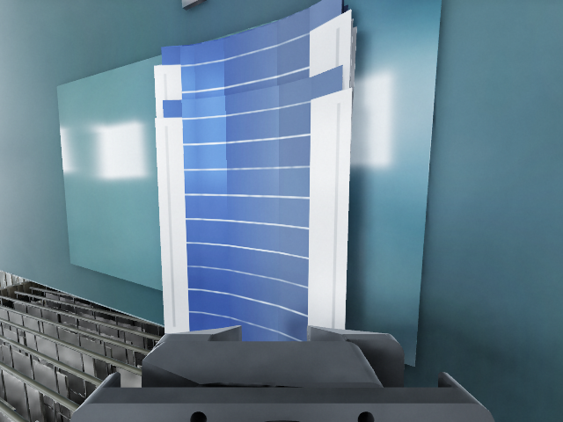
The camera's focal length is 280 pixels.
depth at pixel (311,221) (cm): 18.3
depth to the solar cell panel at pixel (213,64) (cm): 21.3
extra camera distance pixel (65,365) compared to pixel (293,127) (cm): 7.7
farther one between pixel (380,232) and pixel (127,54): pixel (127,54)
